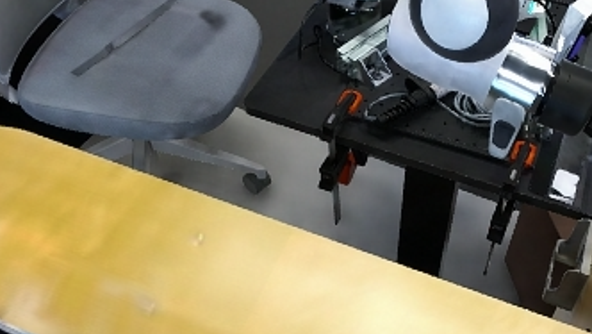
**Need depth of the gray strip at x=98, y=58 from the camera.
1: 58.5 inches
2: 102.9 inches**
1

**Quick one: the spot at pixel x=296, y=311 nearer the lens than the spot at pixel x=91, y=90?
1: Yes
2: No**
1

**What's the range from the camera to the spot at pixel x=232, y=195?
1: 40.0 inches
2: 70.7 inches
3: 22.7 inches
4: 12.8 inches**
2

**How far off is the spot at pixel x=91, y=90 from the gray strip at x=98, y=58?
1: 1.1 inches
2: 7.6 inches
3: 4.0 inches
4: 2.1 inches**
3

